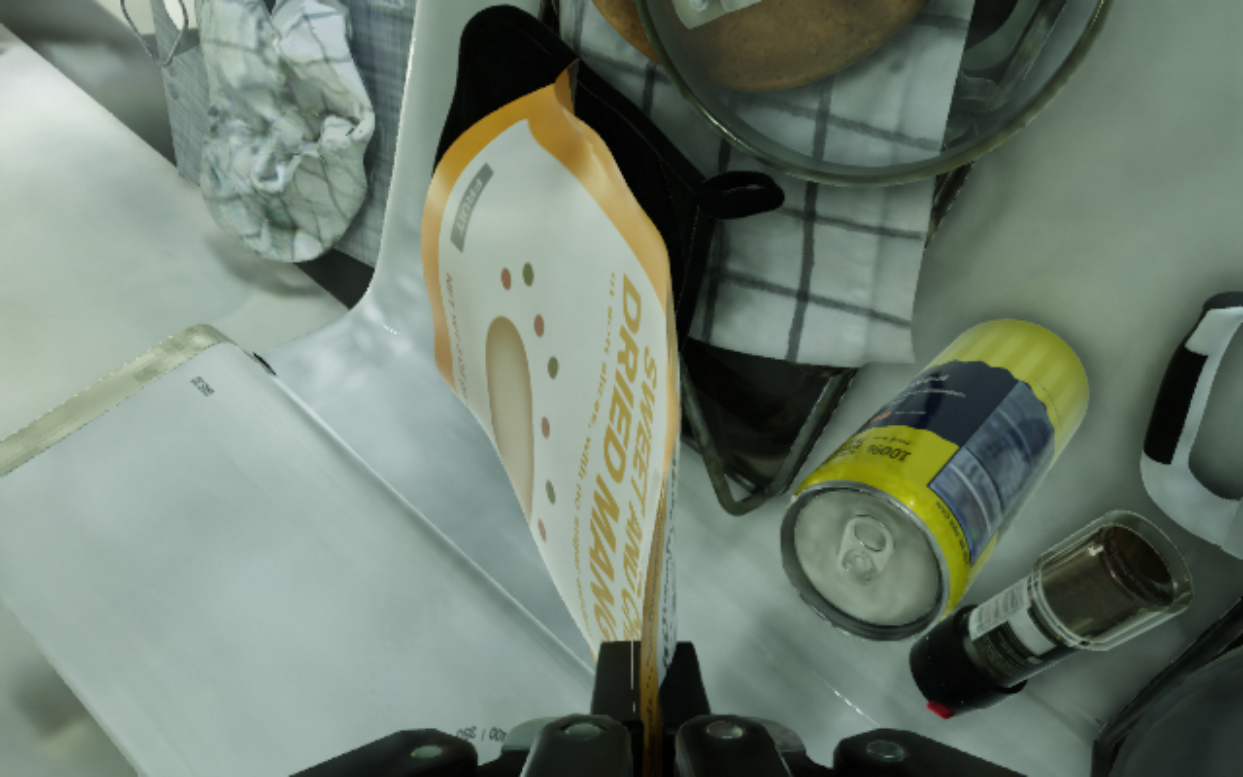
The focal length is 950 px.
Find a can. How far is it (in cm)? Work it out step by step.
Location: (874, 504)
Edge pixels: (876, 413), (1001, 538)
Size in pixels = √((1001 − 876)² + (538 − 413)²) = 177 px
True size ≈ 5.4 cm
Depth = focal length × true size / size in pixels = 950 × 5.4 / 177 = 29.0 cm
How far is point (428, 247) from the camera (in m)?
0.275
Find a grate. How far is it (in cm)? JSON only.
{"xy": [694, 410], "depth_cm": 44.8}
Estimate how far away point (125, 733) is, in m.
0.385
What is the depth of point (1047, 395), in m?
0.331
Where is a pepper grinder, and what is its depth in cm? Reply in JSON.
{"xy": [1098, 583], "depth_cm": 34.9}
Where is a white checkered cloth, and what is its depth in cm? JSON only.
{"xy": [302, 156], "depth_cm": 83.9}
